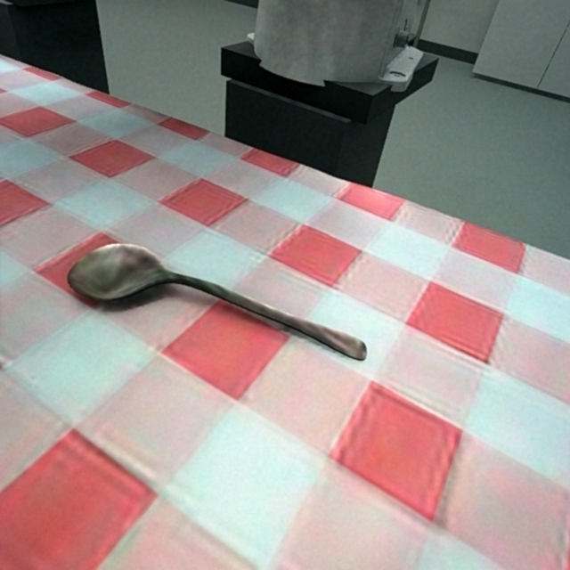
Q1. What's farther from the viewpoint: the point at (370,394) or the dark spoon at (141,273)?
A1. The dark spoon at (141,273)

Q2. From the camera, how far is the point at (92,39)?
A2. 68.2cm

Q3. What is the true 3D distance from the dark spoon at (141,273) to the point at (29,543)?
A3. 11.2cm

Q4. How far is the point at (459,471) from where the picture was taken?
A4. 15.5cm

